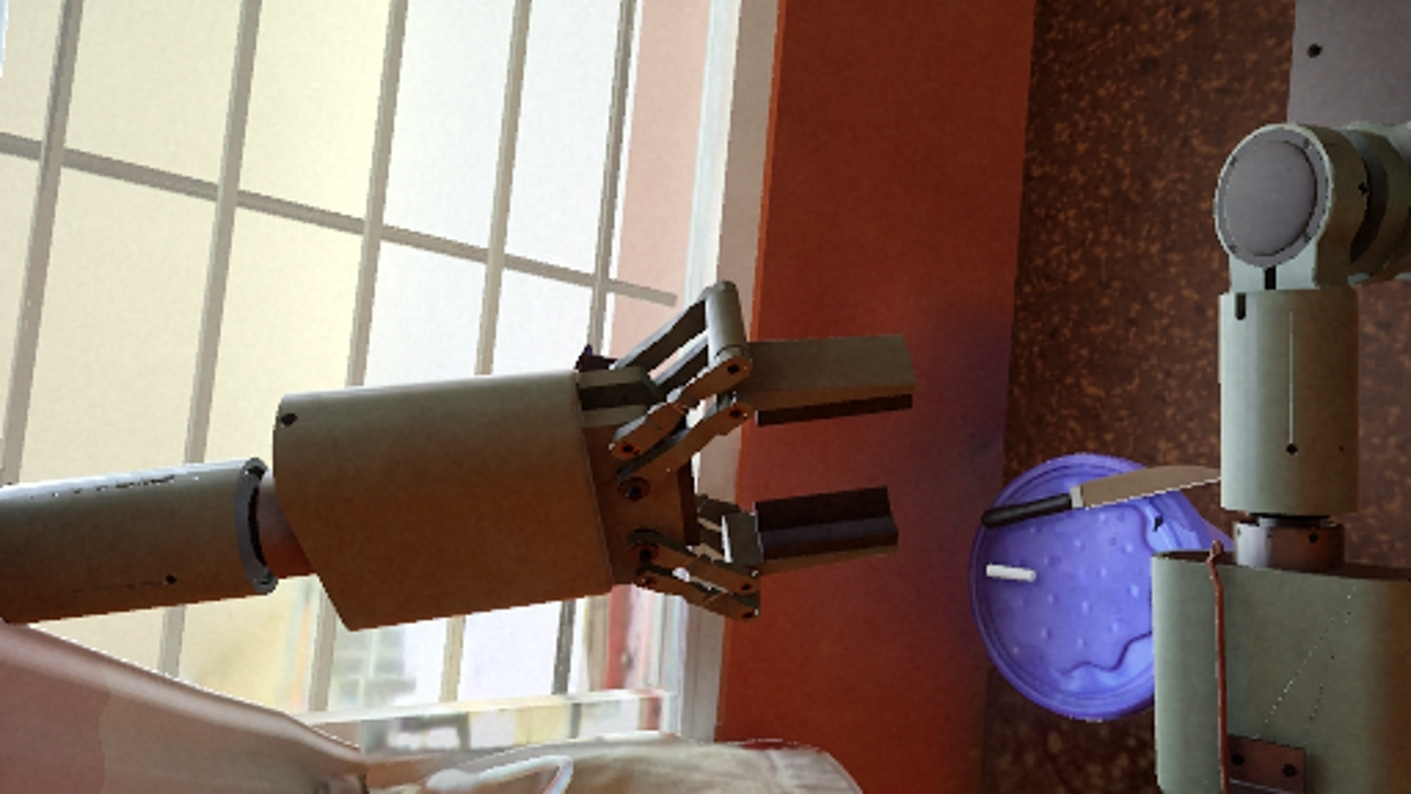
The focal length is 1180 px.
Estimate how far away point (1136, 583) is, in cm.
99.3
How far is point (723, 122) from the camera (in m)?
1.04
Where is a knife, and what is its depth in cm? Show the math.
Position in the image: (1147, 481)
Endpoints: (981, 517), (1208, 468)
Apparent span = sqrt((1208 - 981)**2 + (517 - 468)**2) = 232 px
Physical span ~ 20.9 cm
Depth = focal length * physical span / apparent span = 1180 * 20.9 / 232 = 106.3 cm
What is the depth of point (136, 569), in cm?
37.4
